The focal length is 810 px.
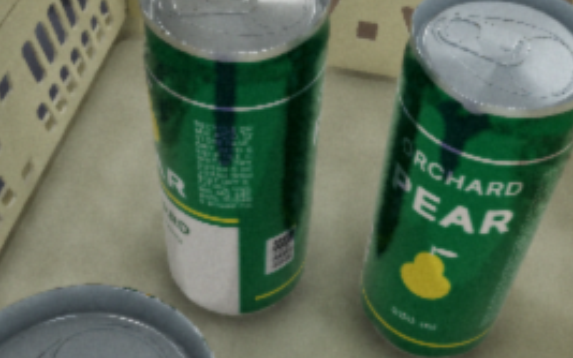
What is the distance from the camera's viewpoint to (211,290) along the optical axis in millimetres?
290

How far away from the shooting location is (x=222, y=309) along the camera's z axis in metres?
0.30

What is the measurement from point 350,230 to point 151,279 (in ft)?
0.27

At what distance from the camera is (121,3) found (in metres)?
0.38

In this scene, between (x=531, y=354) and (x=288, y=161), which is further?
(x=531, y=354)

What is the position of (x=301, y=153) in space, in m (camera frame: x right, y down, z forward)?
(0.005, -0.008, 0.245)

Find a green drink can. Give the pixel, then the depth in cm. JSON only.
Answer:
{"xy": [224, 18], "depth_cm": 21.7}

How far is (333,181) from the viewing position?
1.144 ft

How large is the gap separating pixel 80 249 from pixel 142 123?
7.0cm

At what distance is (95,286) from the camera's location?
157 millimetres

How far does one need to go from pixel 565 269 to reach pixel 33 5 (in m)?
0.23

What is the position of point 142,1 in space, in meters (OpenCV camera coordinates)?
(-0.038, -0.047, 0.215)

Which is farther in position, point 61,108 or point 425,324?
point 61,108

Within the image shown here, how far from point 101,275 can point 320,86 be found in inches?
5.15

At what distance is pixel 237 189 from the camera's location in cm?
24.4

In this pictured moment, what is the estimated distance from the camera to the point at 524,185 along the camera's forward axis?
21.6 cm

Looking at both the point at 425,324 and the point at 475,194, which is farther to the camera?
the point at 425,324

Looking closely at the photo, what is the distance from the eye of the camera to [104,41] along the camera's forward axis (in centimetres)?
37.0
